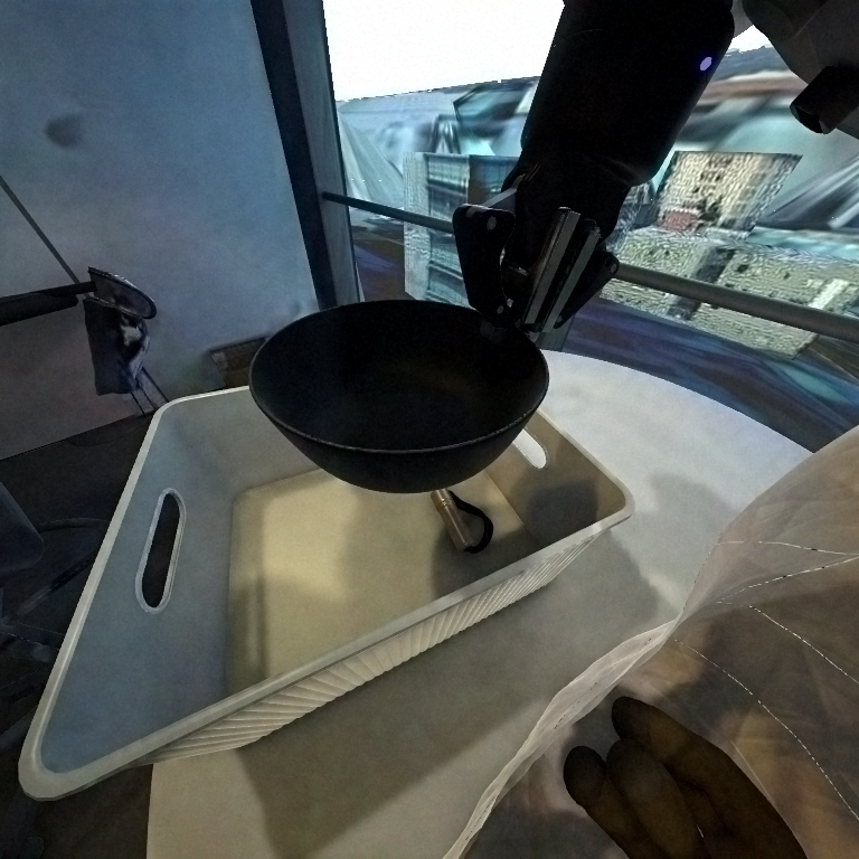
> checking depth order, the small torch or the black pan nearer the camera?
The black pan.
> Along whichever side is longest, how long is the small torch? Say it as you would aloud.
Nine centimetres.
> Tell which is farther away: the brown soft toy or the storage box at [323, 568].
The storage box.
